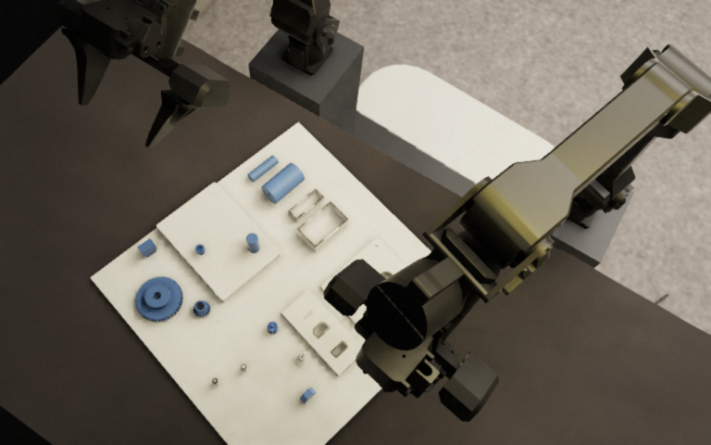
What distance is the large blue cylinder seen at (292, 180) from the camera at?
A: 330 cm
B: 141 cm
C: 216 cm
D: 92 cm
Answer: D
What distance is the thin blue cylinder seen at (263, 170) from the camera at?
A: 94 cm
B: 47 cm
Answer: A
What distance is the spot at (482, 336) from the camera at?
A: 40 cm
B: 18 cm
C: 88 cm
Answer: C
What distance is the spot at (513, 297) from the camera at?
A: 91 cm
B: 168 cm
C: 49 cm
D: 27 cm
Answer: A
